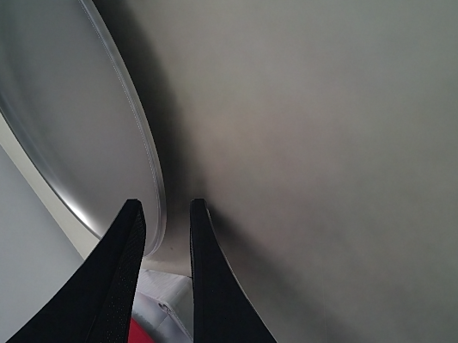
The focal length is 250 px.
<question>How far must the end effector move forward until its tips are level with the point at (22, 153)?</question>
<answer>Around 18.1 cm</answer>
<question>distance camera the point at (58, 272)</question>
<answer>Around 39.3 cm</answer>
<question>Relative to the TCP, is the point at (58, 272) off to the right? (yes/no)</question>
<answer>No</answer>
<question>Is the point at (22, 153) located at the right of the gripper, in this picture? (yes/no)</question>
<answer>No</answer>
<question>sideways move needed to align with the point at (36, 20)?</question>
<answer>6.7 cm left</answer>
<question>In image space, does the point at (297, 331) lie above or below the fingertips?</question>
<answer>Below</answer>
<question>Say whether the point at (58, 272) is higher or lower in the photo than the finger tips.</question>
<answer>Lower</answer>
